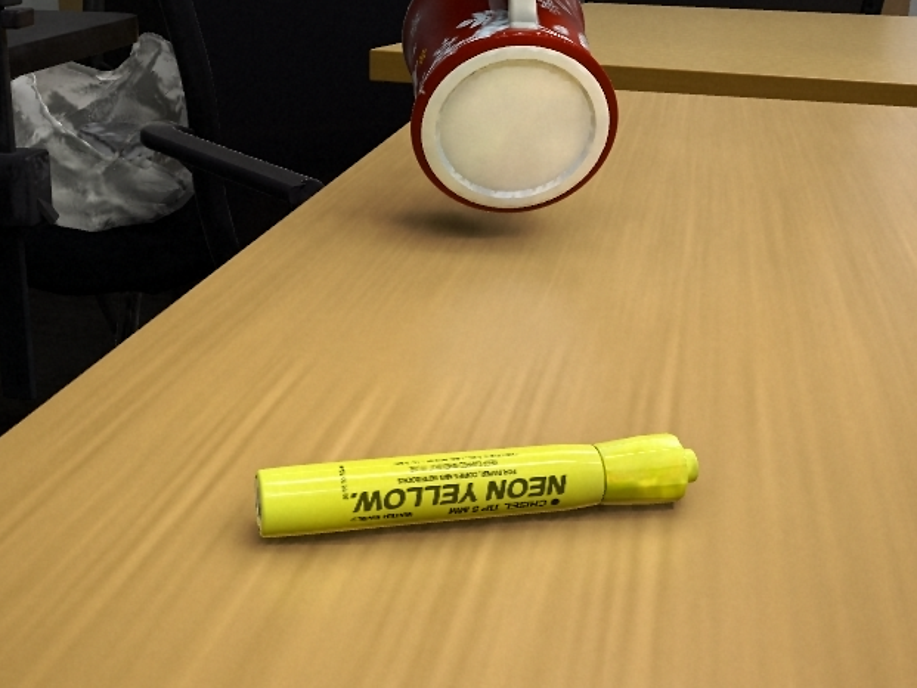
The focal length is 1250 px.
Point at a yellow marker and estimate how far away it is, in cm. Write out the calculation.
Pixel: (312, 486)
Edge pixels: (255, 504), (603, 472)
Apparent span = sqrt((603 - 255)^2 + (504 - 472)^2) = 349 px
True span: about 9.2 cm
Distance from the camera = focal length * true span / apparent span = 1250 * 9.2 / 349 = 33.0 cm
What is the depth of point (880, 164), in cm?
77.4
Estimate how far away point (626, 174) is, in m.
0.733
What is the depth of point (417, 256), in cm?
56.8
